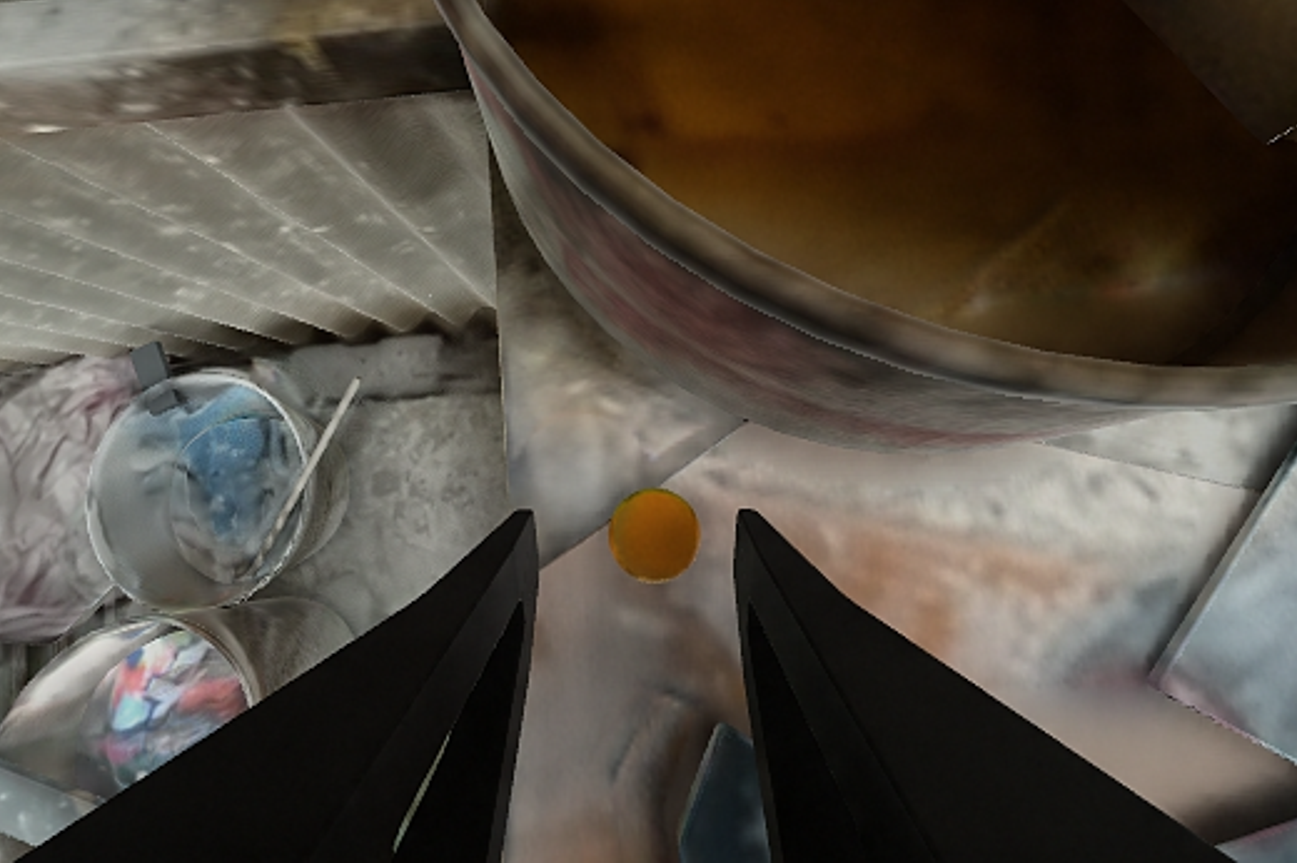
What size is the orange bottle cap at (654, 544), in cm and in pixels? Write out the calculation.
True span ≈ 1.8 cm
Edge pixels: (654, 488), (654, 583)
Apparent span = 583 − 488 = 95 px
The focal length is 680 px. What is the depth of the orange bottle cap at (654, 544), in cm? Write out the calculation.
Distance from the camera = focal length × true span / apparent span = 680 × 1.8 / 95 = 12.9 cm
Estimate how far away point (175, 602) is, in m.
0.754
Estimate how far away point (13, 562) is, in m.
0.809
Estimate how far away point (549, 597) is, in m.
0.132
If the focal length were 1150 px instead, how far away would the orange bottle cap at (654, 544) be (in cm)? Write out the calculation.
Distance from the camera = focal length × true span / apparent span = 1150 × 1.8 / 95 = 21.8 cm
